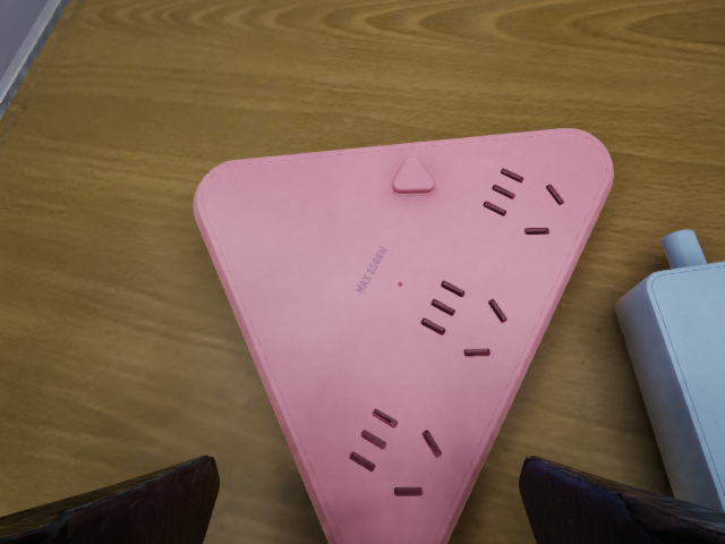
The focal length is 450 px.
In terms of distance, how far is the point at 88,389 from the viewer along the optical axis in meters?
0.18

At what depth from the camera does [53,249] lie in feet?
0.70

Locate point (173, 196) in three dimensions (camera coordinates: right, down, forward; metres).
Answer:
(-0.088, -0.035, 0.210)

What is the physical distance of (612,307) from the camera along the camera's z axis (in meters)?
0.16

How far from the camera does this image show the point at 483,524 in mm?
144

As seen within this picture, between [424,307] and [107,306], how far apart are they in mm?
145

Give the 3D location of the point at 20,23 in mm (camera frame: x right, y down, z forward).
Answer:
(-235, -171, 311)

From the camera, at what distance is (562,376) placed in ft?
0.51

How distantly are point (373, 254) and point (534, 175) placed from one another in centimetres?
5.7

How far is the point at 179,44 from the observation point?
0.24 metres

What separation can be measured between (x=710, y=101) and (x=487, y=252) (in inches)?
4.92

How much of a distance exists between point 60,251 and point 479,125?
19.9 centimetres

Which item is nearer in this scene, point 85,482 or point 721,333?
point 721,333

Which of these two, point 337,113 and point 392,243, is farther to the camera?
point 337,113

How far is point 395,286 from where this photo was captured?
13.3cm

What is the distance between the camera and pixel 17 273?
21.1 cm

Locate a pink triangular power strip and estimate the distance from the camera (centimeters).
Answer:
[423, 292], 13.3 centimeters

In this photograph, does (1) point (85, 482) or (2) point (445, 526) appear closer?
(2) point (445, 526)
